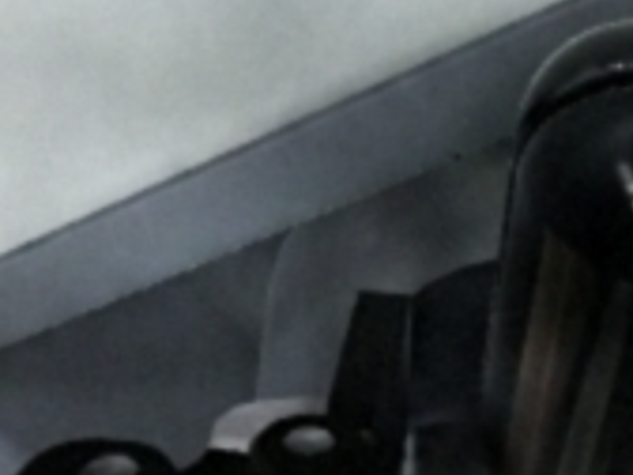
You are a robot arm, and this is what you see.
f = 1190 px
Where along the depth axis is pixel (420, 231), counting from the camera?

Roughly 21.9 cm.

Is pixel (175, 442) at a shallower depth than pixel (212, 175)?

no

Can you estimate how far pixel (435, 88) is from pixel (175, 442)?

Somewhere around 13.3 cm.

Does pixel (435, 88) appear closer to the camera than pixel (619, 62) in this picture?

no

Pixel (367, 92) is how far from the camera?

It's roughly 15.7 cm from the lens.

Calculate the distance from pixel (420, 231) to pixel (367, 92).

Just about 6.5 cm.

